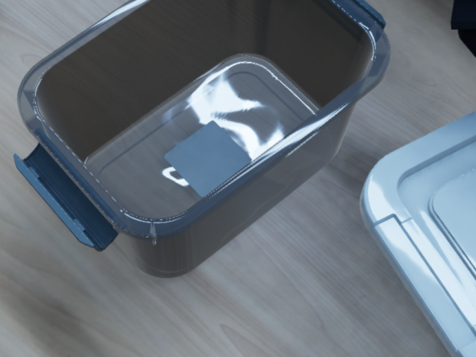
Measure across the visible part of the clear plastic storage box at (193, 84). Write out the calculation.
Actual size ~ 18.8 cm
Endpoints: (128, 1), (283, 199)
Size in the image = sqrt((283 - 128)**2 + (199 - 1)**2) = 251 px
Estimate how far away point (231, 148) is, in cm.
77.7
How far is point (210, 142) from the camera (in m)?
0.780
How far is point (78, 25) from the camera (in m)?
0.845
